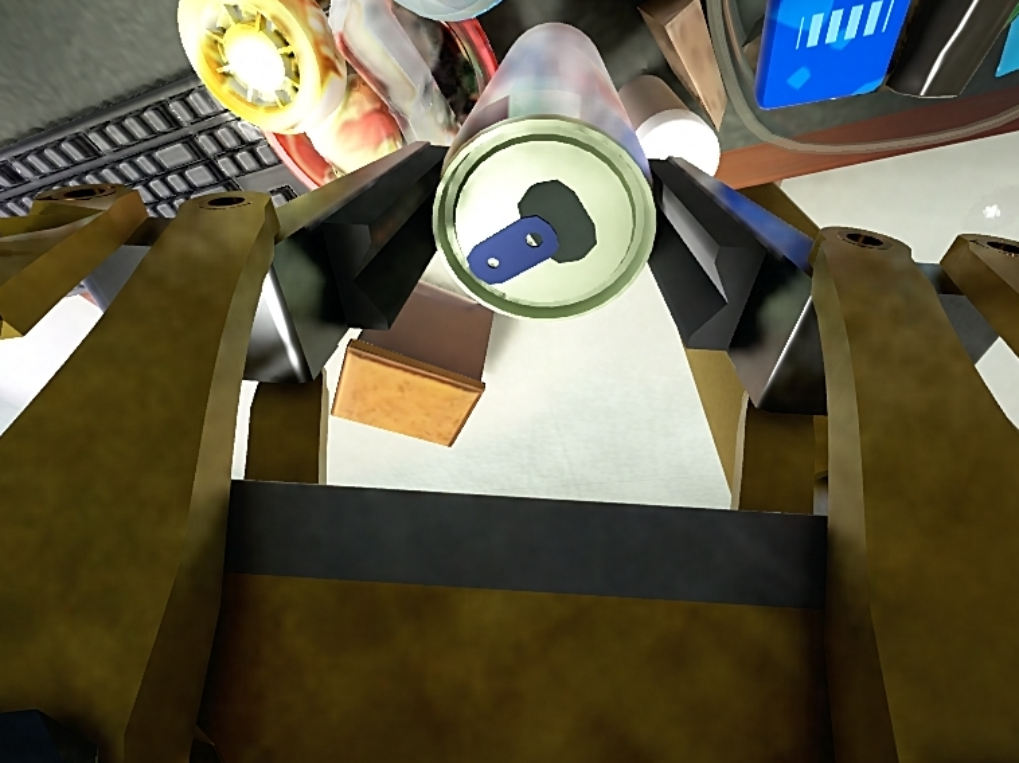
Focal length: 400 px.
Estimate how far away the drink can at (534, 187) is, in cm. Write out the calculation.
Physical size ≈ 6.8 cm
Edges: (488, 85), (591, 312)
Size in pixels = √((591 - 488)² + (312 - 85)²) = 249 px
Distance from the camera = focal length × physical size / size in pixels = 400 × 6.8 / 249 = 10.9 cm
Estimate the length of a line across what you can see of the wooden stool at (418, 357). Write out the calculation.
Physical size ≈ 40.8 cm
Edges: (398, 433), (437, 286)
Size in pixels = √((437 - 398)² + (433 - 286)²) = 152 px
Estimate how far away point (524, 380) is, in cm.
138.2
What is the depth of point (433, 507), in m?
0.02
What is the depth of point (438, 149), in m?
0.11
